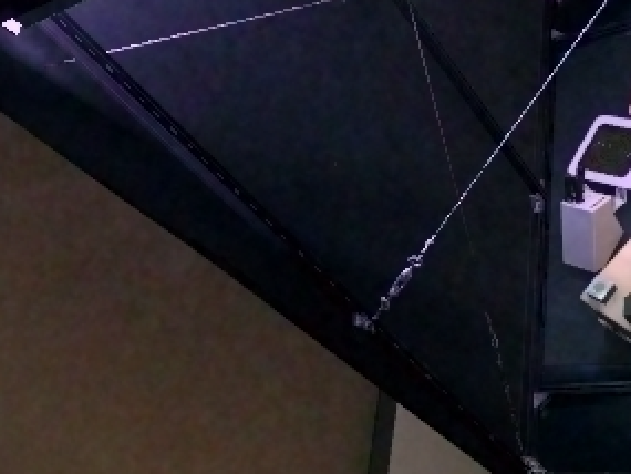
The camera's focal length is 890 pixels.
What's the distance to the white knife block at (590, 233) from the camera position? Around 1.71 meters.
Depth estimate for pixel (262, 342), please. Pixel (262, 342) sits about 2.29 meters away.
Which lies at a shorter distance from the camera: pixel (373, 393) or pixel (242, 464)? Pixel (242, 464) is in front.
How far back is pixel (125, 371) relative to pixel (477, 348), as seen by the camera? Approximately 0.32 meters.
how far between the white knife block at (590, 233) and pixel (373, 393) Roughly 1.15 meters.
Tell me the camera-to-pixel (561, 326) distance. Pixel (561, 326) sits about 1.75 meters away.
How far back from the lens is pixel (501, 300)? About 1.68 meters from the camera.
